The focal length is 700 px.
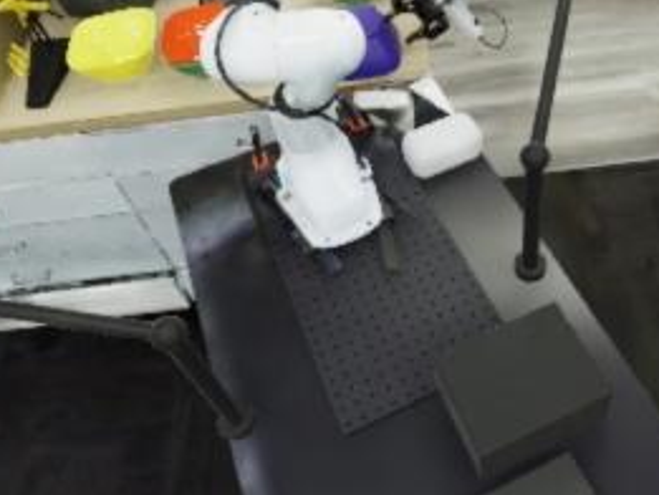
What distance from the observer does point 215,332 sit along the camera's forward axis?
1265 millimetres

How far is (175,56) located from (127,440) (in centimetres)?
113.1

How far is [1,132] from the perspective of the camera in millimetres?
1659

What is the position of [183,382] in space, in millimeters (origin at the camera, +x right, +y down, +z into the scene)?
(-424, 388, 2215)

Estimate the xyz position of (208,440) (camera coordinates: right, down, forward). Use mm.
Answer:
(-328, 527, 2097)

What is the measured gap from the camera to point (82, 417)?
2.221m

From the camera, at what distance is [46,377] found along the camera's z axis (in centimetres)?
232.4

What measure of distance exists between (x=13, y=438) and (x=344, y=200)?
1.496 metres

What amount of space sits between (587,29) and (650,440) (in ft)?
7.114

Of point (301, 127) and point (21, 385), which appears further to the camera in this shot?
point (21, 385)

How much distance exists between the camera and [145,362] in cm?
228.0

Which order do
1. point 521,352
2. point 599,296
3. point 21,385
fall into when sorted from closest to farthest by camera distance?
1. point 521,352
2. point 599,296
3. point 21,385

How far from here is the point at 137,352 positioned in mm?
2306

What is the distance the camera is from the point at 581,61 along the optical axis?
2627 mm

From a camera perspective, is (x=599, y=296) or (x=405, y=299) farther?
(x=599, y=296)

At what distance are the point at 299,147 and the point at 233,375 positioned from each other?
1.276 ft

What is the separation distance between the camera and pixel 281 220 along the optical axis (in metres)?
1.345

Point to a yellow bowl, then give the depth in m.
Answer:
[130, 36], 1.727 m
